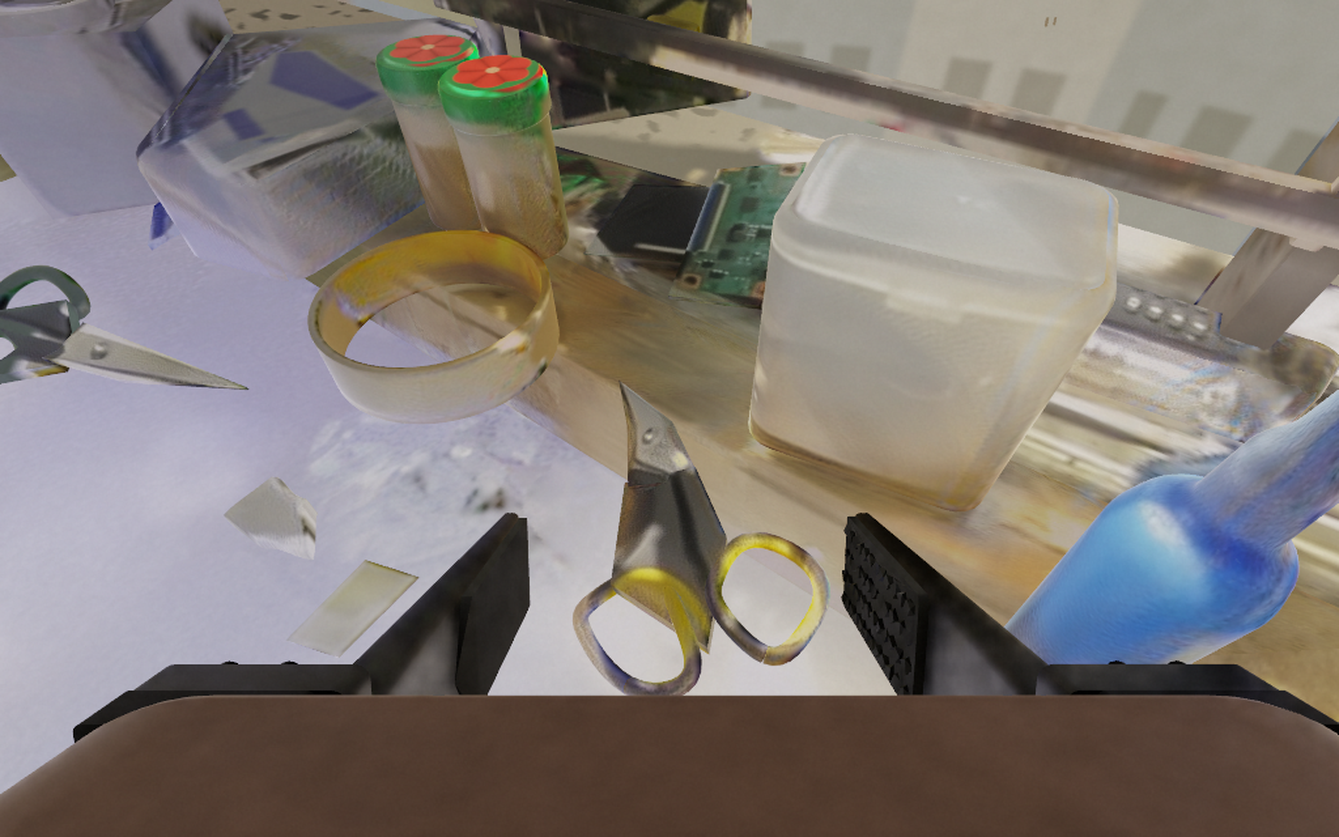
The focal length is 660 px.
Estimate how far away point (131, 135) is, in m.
0.294
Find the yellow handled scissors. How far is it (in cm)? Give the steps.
Pixel: (674, 582)
Edge pixels: (583, 649), (715, 511)
Apparent size = √((715 - 583)² + (649 - 511)²) = 191 px
Physical size ≈ 5.1 cm
Depth = focal length × physical size / apparent size = 660 × 5.1 / 191 = 17.6 cm
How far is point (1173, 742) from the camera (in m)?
0.061
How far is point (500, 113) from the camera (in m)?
0.226
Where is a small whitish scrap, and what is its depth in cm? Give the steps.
Pixel: (273, 517)
Edge pixels: (247, 495), (310, 545)
Apparent size = √((310 - 247)² + (545 - 495)²) = 80 px
Physical size ≈ 2.3 cm
Depth = focal length × physical size / apparent size = 660 × 2.3 / 80 = 19.0 cm
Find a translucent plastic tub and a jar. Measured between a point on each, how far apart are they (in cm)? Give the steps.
Translucent plastic tub: pixel (978, 266), depth ≈ 14.8 cm
Jar: pixel (511, 152), depth ≈ 23.9 cm
Difference in the image plane ≈ 14.2 cm
Depth difference = 23.9 - 14.8 = 9.1 cm
Distance = √(difference in the image plane² + depth difference²) = √(14.2² + 9.1²) = 16.9 cm
